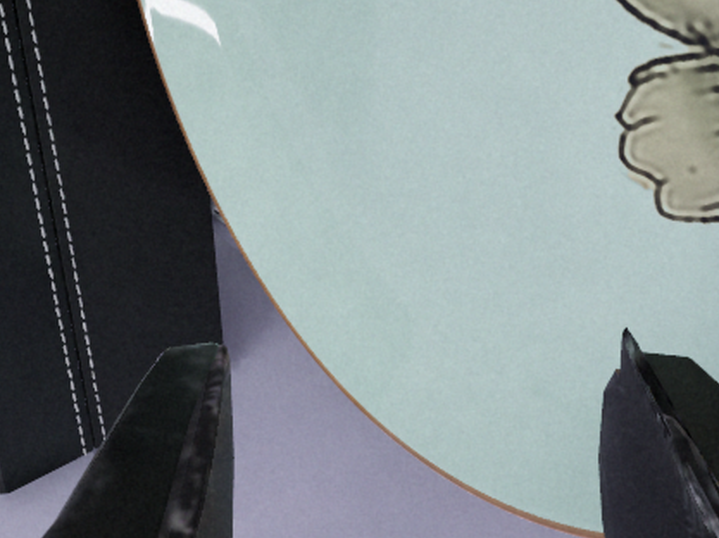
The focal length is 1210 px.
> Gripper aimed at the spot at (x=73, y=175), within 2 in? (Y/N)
N
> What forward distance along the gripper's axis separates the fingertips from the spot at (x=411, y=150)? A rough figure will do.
15 cm
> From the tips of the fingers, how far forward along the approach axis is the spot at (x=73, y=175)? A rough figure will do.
21 cm
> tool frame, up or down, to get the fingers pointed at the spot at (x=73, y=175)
down
